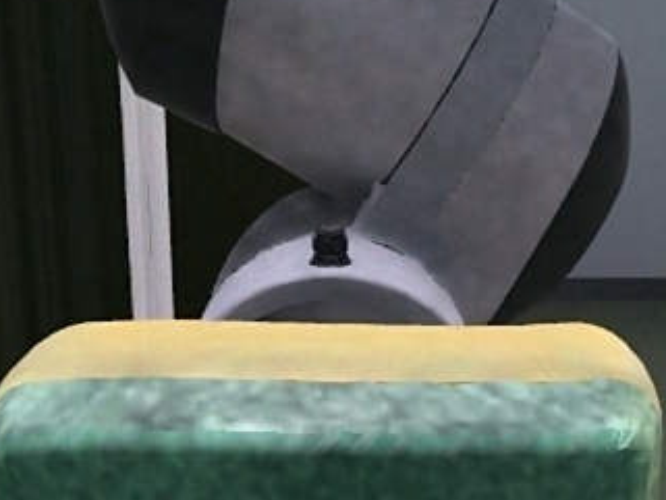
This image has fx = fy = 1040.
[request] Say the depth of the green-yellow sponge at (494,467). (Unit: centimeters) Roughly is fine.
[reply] 9 cm
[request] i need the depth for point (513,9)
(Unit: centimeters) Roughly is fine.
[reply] 32 cm
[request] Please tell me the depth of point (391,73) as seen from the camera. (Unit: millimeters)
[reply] 309 mm
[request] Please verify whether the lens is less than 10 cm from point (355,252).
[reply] no
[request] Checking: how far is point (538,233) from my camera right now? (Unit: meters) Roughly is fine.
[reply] 0.33 m
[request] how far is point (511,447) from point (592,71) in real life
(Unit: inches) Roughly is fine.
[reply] 10 in
